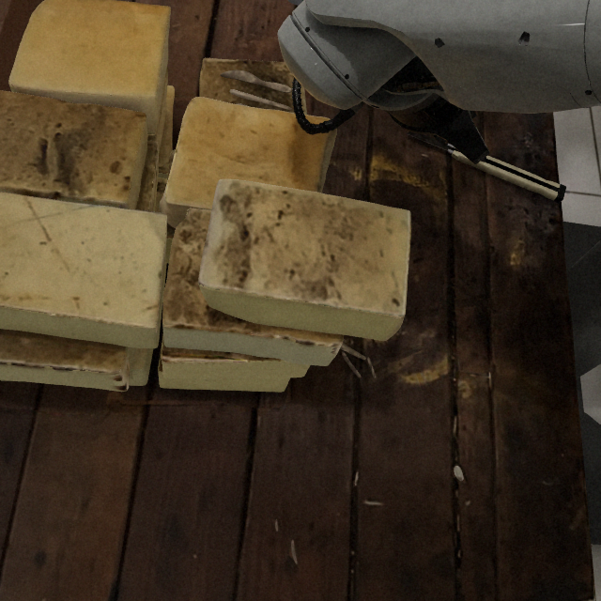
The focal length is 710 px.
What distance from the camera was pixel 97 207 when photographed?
54.9 cm

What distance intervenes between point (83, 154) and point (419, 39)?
29.7 cm

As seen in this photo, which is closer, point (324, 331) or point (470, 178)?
point (324, 331)

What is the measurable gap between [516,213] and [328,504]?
38.4 cm

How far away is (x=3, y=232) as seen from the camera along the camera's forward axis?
0.529 m

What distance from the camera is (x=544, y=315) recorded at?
741 mm

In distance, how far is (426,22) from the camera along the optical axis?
38.2cm

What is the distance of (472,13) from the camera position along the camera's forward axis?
0.366 metres

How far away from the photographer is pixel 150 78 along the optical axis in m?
0.605

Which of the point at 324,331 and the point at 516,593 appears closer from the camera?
the point at 324,331

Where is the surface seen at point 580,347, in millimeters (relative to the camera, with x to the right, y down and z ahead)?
(464, 78, 1178)

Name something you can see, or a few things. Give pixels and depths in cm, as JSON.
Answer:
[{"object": "cream foam block", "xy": [259, 272], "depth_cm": 49.5}, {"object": "cream utility knife", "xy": [554, 188], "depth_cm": 79.7}]

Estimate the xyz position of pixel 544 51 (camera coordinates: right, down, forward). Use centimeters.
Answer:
(12.3, -12.6, 35.9)

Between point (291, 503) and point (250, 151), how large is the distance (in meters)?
0.306

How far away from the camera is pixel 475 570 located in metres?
0.625

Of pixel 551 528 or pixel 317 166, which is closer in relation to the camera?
pixel 317 166

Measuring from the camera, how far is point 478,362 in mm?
708

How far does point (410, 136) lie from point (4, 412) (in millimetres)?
513
